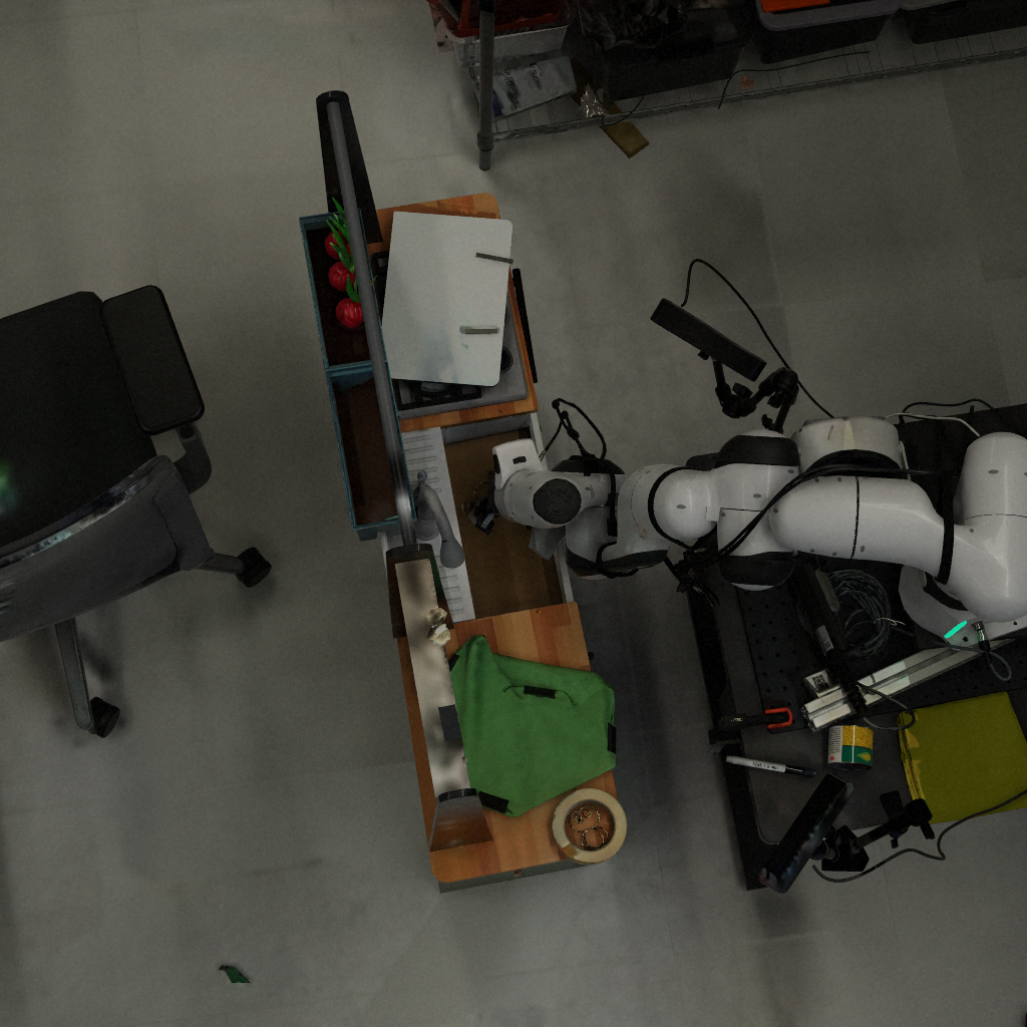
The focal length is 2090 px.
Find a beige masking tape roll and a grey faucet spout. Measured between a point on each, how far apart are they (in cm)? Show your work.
Beige masking tape roll: at (621, 831), depth ≈ 317.1 cm
Grey faucet spout: at (426, 507), depth ≈ 320.1 cm
Difference in the image plane ≈ 57.5 cm
Depth difference = 320.1 - 317.1 = 3.0 cm
Total distance = sqrt(difference in the image plane^2 + depth difference^2) = sqrt(57.5^2 + 3.0^2) = 57.6 cm
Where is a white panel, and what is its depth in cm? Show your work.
Location: (457, 332)
Edge pixels: (385, 293), (505, 305)
Apparent size = sqrt((505 - 385)^2 + (305 - 293)^2) = 121 px
True size ≈ 19.7 cm
Distance = focal length * true size / apparent size = 2090 * 19.7 / 121 = 340.3 cm
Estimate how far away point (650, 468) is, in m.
2.952
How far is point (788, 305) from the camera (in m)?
4.071
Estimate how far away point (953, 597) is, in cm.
293.9
